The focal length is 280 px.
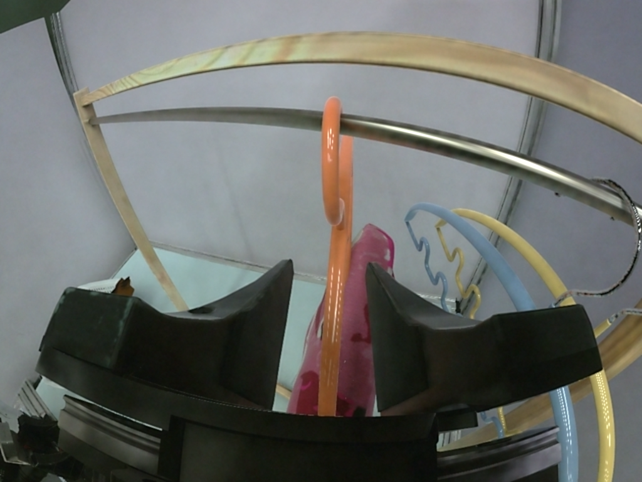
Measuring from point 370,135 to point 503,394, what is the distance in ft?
0.329

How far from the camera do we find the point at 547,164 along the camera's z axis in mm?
74

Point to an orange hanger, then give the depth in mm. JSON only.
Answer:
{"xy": [334, 174], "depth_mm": 102}

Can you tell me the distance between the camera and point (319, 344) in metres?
0.244

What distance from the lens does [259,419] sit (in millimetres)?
24

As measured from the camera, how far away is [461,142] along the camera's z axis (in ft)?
0.289

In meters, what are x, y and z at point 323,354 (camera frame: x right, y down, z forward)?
(0.002, 0.066, 0.154)

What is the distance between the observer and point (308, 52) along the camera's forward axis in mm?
94

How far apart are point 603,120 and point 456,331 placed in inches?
3.37

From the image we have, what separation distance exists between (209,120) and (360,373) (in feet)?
0.699

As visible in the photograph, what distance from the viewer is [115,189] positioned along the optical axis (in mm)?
357

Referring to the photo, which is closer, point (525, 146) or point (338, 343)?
point (338, 343)

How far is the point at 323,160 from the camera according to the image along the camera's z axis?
101 millimetres

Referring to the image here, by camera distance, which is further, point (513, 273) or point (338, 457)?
point (513, 273)

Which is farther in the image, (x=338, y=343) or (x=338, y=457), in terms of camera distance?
(x=338, y=343)

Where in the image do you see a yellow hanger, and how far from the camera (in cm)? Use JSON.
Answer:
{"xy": [595, 380], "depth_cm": 8.1}

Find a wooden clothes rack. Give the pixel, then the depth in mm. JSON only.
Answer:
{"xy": [493, 65], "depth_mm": 64}

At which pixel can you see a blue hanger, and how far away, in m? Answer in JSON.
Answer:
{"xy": [503, 274], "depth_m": 0.137}

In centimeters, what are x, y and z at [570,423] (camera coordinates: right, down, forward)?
(11.9, 8.7, 7.4)

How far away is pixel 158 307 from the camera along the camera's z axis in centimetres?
72.4

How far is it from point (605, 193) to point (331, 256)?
0.487 ft
